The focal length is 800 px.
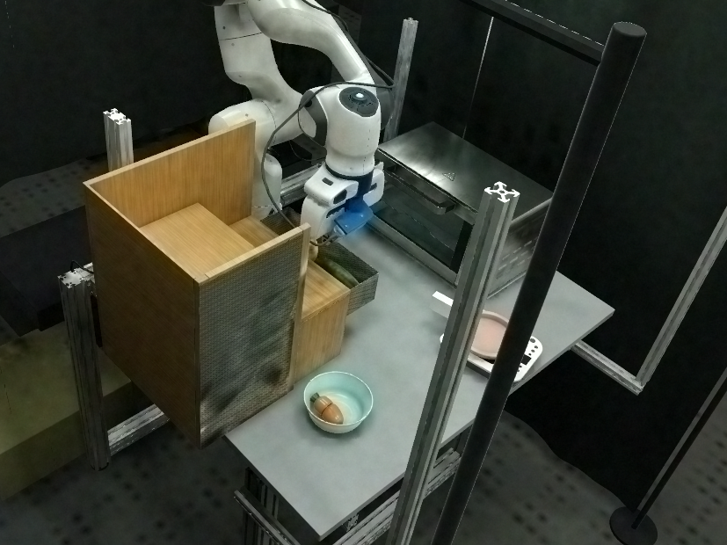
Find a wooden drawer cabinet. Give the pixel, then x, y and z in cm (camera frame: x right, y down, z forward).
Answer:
(173, 274), at (-28.4, 0.3, 118.7)

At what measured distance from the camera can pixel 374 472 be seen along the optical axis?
141.7cm

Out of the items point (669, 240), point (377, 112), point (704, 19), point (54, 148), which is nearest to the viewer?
point (377, 112)

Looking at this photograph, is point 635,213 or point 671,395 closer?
point 635,213

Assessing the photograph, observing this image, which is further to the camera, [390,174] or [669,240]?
[669,240]

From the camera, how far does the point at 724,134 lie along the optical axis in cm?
175.2

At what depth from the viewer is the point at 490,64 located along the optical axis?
215.0 cm

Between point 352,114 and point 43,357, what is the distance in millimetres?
1485

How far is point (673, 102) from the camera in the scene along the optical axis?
182.1cm

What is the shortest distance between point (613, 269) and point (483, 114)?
1.803 ft

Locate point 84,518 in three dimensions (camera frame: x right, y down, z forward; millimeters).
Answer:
(-778, 686, 2202)

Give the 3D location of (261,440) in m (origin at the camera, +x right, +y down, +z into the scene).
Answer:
(-0.184, 0.304, 1.435)

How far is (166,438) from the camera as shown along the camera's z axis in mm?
2441

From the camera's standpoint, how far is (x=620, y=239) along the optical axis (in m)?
2.065

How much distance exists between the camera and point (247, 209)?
5.315ft

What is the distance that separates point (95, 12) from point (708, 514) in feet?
7.655

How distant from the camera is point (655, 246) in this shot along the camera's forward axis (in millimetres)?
1980

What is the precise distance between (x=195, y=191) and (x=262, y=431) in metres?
0.459
